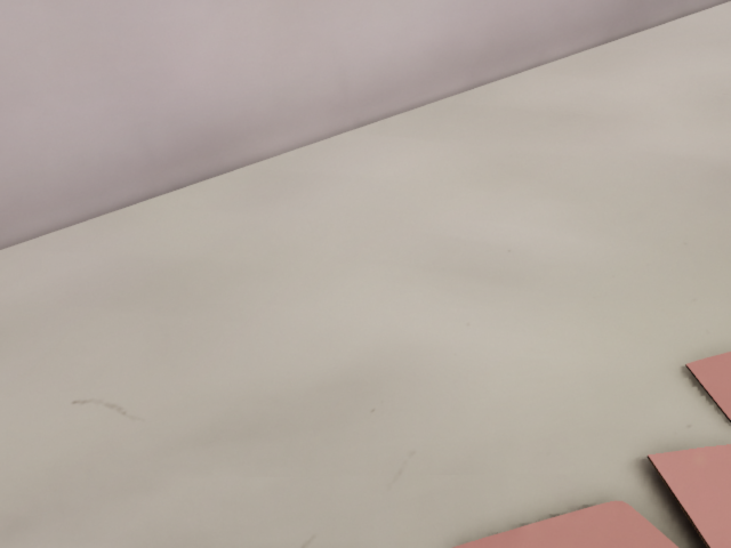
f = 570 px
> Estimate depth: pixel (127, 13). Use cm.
41.6 centimetres.
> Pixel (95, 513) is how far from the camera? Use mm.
231 millimetres.
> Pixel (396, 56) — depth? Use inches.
20.5 inches.
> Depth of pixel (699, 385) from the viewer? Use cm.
23.3 centimetres.
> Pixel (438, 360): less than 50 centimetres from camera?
Yes.
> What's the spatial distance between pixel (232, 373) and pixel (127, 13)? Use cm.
29.4 centimetres.
